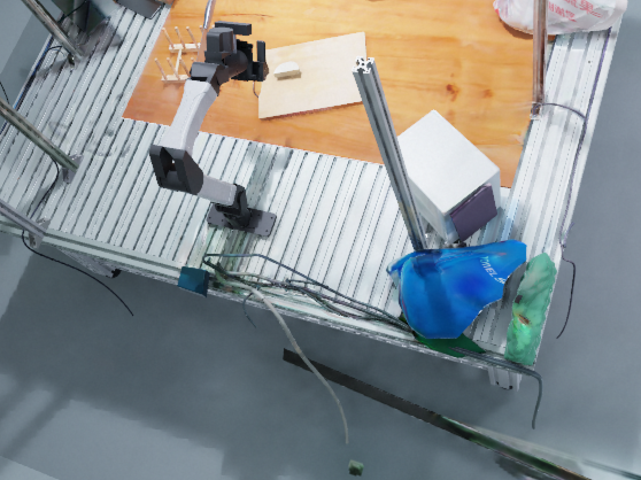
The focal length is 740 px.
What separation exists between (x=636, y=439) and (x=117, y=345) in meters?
1.879

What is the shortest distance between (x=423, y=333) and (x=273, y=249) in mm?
490

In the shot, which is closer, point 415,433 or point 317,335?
point 415,433

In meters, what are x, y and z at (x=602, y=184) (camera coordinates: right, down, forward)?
(1.004, -0.198, 2.638)

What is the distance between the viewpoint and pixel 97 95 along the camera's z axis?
2.402 m

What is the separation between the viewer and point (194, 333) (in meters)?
2.808

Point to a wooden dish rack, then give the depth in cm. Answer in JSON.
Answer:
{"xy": [182, 79], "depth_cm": 229.5}

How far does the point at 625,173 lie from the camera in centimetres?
263.2

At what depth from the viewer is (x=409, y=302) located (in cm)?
176.0

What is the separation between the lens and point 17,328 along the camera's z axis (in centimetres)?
301.2

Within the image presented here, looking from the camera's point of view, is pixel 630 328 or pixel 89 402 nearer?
pixel 630 328

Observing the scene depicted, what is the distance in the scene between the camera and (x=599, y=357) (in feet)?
7.928

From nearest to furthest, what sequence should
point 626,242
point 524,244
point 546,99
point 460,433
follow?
point 524,244 → point 546,99 → point 460,433 → point 626,242

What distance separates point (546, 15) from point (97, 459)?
7.040 ft

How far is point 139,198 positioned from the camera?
7.195 feet

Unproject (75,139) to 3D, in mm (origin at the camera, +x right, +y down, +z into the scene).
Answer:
(-779, -319, 2346)

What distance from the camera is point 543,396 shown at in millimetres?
2412

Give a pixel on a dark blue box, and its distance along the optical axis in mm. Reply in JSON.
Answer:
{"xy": [187, 280], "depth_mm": 2006}

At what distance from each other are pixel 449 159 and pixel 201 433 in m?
1.453
